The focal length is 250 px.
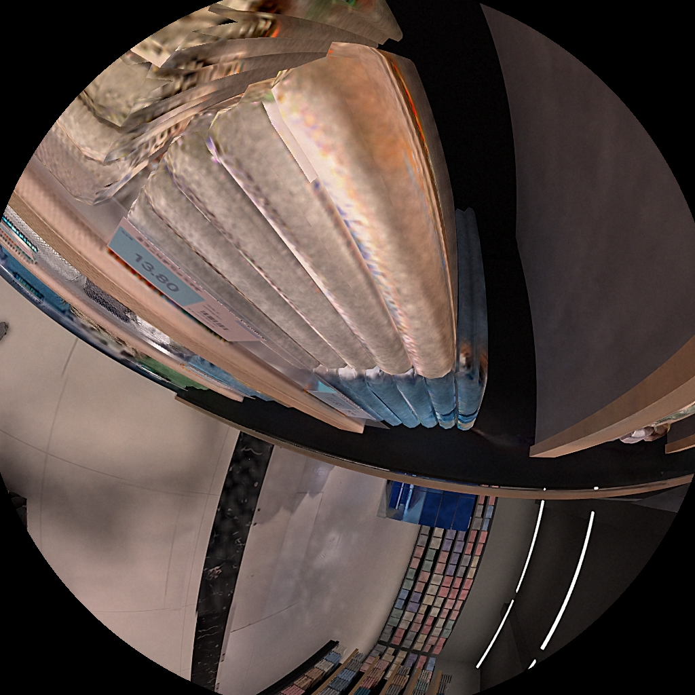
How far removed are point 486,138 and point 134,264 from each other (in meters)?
0.456

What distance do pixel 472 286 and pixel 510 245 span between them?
319 millimetres

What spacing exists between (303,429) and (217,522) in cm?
76.8

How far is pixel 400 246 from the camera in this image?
0.229 ft

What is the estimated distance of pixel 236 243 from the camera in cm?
8.5

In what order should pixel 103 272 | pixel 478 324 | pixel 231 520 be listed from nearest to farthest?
pixel 103 272
pixel 478 324
pixel 231 520

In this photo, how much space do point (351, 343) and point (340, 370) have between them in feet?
0.240

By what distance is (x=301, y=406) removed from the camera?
24.6cm

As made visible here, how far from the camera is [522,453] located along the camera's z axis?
0.272 m

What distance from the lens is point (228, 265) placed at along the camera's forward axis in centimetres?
9.9

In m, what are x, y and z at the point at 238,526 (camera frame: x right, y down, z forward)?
(-0.472, 0.774, 0.841)

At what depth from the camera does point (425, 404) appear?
22.3 centimetres

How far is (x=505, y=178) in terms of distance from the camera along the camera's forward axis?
0.994ft

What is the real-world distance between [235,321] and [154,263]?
0.166 ft

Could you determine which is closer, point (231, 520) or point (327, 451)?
point (327, 451)

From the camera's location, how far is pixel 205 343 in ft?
0.458

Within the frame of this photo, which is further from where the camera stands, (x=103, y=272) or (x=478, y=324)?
(x=478, y=324)

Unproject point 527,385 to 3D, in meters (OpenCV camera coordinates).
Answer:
(0.270, 0.057, 0.312)

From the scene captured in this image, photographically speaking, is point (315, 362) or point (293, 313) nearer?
point (293, 313)

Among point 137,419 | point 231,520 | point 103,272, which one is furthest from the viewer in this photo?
point 231,520

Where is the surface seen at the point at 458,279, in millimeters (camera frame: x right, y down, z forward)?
(102, -62, 212)

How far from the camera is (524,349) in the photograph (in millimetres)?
339

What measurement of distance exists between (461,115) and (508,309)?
13.11 inches
